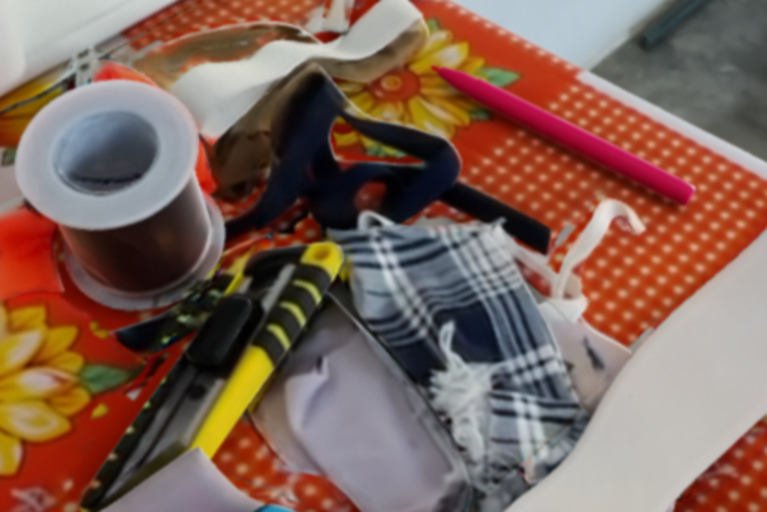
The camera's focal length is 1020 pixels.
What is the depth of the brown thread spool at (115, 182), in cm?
34.7
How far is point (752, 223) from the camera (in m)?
0.418
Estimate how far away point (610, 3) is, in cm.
158.1
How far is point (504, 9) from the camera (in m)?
1.308
